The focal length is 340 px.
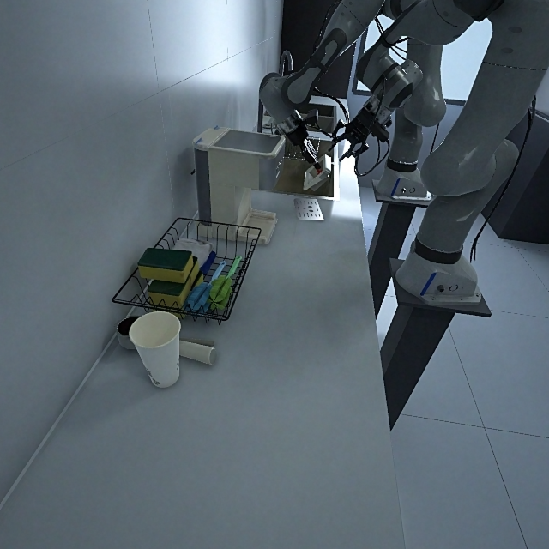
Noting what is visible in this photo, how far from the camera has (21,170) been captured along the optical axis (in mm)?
451

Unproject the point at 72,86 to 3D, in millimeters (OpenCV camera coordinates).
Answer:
(-307, -286, 523)

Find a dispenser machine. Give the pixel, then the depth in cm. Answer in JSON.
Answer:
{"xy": [199, 143], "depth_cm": 92.0}

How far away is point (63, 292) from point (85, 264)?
67 mm

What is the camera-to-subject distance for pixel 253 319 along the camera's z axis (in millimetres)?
817

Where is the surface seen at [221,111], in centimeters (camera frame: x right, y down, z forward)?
(-20.4, -63.3, 133.4)

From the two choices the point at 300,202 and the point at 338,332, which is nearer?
the point at 338,332

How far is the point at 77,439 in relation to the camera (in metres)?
0.57

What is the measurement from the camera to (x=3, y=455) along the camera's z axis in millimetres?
489

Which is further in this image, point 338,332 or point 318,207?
point 318,207

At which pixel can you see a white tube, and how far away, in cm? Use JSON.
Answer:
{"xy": [202, 352], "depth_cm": 69.1}

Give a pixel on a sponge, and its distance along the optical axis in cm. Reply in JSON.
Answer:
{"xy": [179, 271], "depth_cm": 74.1}

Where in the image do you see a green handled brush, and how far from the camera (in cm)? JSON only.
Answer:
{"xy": [220, 293], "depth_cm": 77.9}

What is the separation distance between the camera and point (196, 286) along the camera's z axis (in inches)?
32.77

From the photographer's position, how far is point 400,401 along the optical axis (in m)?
1.23

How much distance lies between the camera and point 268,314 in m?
0.83

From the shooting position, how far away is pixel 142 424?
0.60 meters

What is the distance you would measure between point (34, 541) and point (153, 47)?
0.90m

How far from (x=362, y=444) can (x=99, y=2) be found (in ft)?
2.81

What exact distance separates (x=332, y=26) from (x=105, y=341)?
1089 mm

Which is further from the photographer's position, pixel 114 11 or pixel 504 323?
pixel 504 323

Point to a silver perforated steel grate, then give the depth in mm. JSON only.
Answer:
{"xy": [316, 212], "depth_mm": 1254}
